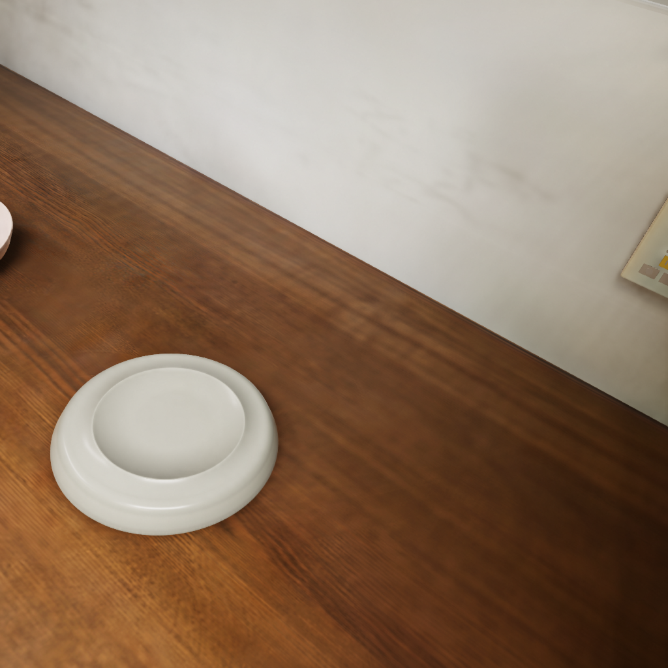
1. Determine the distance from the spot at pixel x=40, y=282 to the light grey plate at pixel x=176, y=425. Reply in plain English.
I'd say 264 millimetres.
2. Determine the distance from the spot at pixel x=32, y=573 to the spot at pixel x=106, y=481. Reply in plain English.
I'd say 72 millimetres.
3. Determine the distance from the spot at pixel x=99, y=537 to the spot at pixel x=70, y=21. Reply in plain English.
I'd say 852 millimetres.
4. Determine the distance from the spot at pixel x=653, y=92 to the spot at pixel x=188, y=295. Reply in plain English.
I'd say 500 millimetres.
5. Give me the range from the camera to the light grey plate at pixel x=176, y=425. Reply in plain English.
460 millimetres or so.
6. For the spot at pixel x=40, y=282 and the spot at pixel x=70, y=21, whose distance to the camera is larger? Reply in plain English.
The spot at pixel x=70, y=21 is more distant.
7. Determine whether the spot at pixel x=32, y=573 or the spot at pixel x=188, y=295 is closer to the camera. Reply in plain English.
Looks like the spot at pixel x=32, y=573.
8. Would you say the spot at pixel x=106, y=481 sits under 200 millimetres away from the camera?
Nope.
